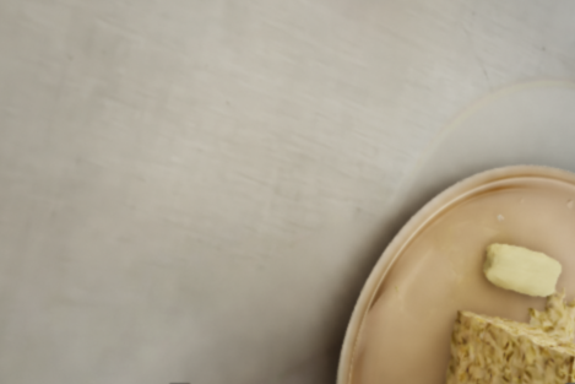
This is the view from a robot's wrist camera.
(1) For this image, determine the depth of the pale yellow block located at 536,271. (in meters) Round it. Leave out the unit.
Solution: 0.46
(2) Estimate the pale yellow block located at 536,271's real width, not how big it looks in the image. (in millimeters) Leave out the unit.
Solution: 30
